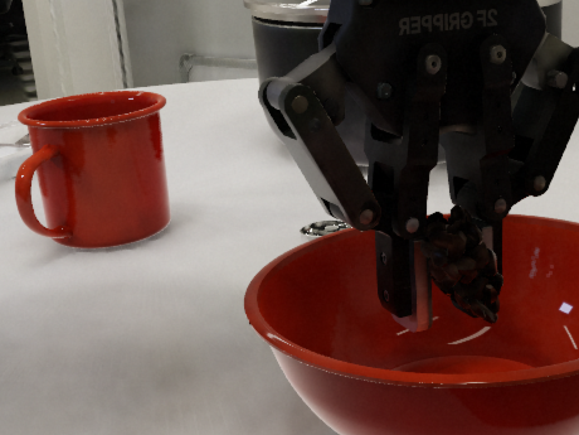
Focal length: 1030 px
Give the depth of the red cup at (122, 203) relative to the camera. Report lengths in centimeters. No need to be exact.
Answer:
63
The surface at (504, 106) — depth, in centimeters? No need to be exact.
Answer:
36
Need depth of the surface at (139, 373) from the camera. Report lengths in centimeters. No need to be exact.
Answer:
47
